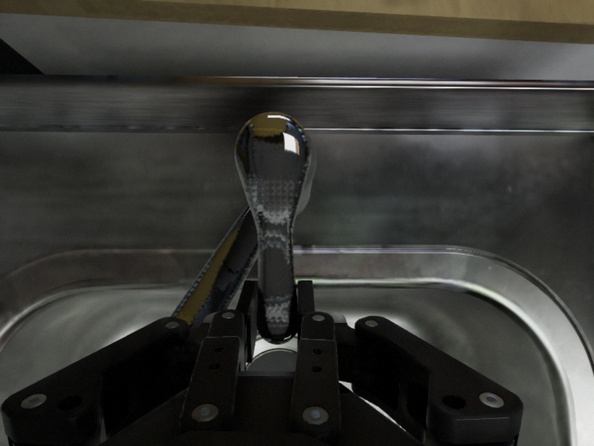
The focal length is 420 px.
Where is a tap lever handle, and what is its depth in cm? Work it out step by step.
Position in the image: (264, 174)
Opposite edges: (273, 112), (273, 343)
Apparent span = 343 - 112 = 231 px
Actual span: about 11.0 cm
Distance = focal length * actual span / apparent span = 420 * 11.0 / 231 = 20.0 cm
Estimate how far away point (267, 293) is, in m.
0.18
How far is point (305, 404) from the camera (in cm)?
9.9
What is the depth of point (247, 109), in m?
0.28
